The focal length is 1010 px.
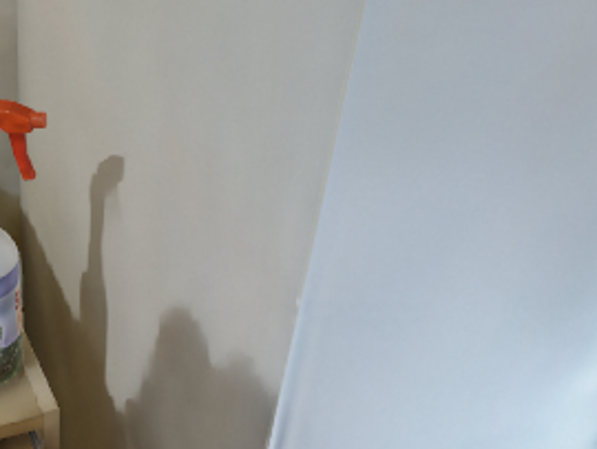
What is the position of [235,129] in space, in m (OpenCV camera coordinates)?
(-0.045, -0.066, 0.723)

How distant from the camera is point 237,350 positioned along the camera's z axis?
2.538ft

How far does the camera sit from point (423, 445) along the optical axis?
831 millimetres

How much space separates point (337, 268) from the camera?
0.659m

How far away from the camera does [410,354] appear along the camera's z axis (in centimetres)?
74.8

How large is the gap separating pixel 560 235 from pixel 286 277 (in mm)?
203

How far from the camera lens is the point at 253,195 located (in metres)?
0.710

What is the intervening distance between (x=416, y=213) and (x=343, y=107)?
0.360 ft

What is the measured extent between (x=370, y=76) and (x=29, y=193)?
91.6 cm

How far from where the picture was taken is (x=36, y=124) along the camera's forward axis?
84.6cm

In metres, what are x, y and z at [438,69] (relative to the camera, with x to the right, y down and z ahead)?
(0.078, -0.086, 0.598)

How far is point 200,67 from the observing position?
0.767 meters

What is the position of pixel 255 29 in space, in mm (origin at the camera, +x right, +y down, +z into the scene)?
(-29, -125, 673)

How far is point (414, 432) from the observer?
81.3cm

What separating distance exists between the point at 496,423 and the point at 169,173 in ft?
1.141

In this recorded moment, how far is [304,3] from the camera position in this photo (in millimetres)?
610
